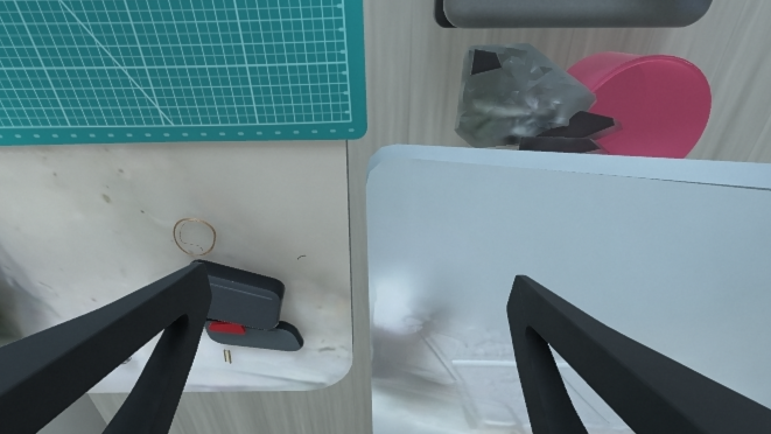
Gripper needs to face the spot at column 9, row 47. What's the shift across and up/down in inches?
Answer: 6.8 inches left, then 1.9 inches up.
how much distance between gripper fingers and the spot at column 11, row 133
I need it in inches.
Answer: 8.9 inches.
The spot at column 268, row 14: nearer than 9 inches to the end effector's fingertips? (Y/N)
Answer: Y.
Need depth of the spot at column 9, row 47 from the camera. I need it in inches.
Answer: 7.6 inches.
